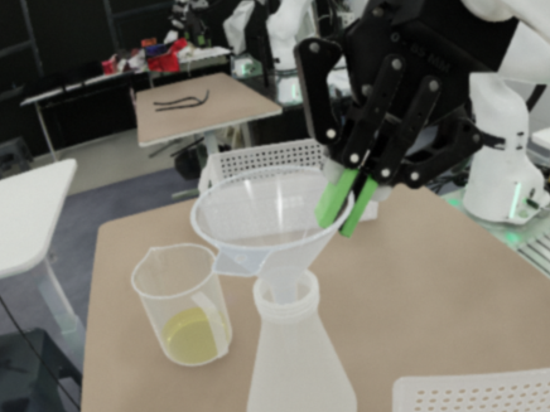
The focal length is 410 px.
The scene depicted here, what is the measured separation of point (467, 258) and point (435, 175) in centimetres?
35.4

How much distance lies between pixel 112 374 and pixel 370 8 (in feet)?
1.477

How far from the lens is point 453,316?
1.457ft

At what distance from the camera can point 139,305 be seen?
537mm

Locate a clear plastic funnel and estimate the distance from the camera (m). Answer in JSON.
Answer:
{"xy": [264, 200], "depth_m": 0.289}

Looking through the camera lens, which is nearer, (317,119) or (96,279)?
(317,119)

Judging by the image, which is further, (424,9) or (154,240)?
(154,240)

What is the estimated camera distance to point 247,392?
1.299 feet

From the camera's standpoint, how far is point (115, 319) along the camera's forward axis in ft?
1.689

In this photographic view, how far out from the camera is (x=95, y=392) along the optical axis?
0.405 m

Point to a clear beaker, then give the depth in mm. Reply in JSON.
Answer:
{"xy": [186, 284], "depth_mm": 475}

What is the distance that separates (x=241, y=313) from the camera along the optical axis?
0.505m

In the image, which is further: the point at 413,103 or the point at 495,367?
the point at 495,367

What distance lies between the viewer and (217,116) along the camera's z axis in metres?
1.676

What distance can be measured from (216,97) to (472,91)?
1.490 metres

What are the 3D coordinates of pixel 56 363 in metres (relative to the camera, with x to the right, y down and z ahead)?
(-0.655, 0.486, 1.063)

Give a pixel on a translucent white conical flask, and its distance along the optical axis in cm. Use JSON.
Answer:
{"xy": [293, 383], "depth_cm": 29.0}

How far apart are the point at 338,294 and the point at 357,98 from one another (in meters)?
0.333

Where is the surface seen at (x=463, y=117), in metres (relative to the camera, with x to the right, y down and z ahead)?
(0.115, -0.052, 0.228)

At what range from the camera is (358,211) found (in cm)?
23.9
